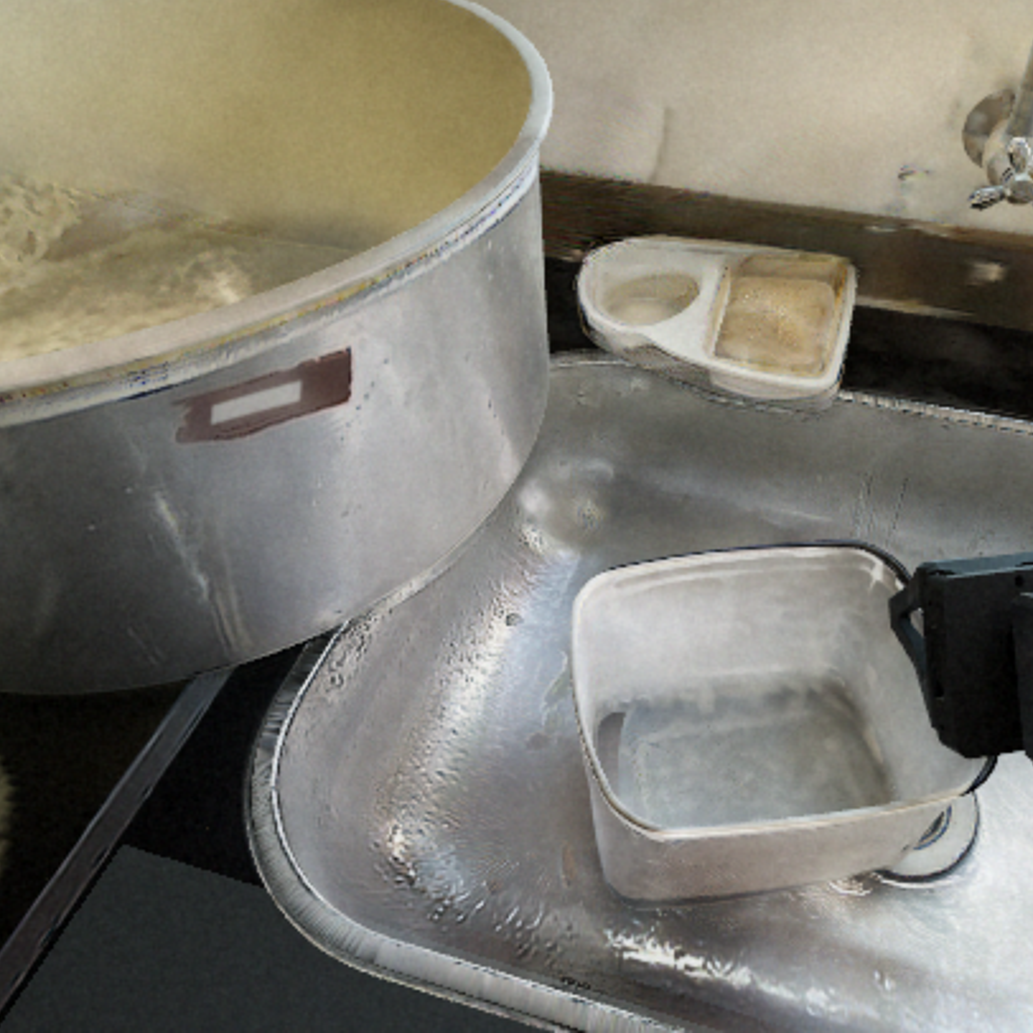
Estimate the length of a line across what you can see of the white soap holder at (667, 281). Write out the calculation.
True size: about 16.9 cm
Edges: (578, 312), (847, 337)
Apparent size = sqrt((847 - 578)^2 + (337 - 312)^2) = 270 px
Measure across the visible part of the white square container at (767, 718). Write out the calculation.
True size: about 16.2 cm
Edges: (754, 545), (810, 885)
Apparent size = sqrt((810 - 754)^2 + (885 - 545)^2) = 345 px
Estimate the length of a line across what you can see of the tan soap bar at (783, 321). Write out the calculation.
True size: about 6.6 cm
Edges: (725, 311), (828, 330)
Apparent size = sqrt((828 - 725)^2 + (330 - 311)^2) = 105 px
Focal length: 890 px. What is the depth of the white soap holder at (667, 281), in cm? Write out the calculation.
Distance from the camera = focal length * true size / apparent size = 890 * 16.9 / 270 = 55.7 cm
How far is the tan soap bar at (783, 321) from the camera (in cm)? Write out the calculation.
Distance from the camera = focal length * true size / apparent size = 890 * 6.6 / 105 = 55.9 cm
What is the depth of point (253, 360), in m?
0.27
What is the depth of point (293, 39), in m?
0.55
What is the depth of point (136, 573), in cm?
30.6
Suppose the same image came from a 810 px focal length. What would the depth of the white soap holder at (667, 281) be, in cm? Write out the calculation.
Distance from the camera = focal length * true size / apparent size = 810 * 16.9 / 270 = 50.7 cm
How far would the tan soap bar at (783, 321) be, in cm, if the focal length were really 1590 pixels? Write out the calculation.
Distance from the camera = focal length * true size / apparent size = 1590 * 6.6 / 105 = 99.9 cm
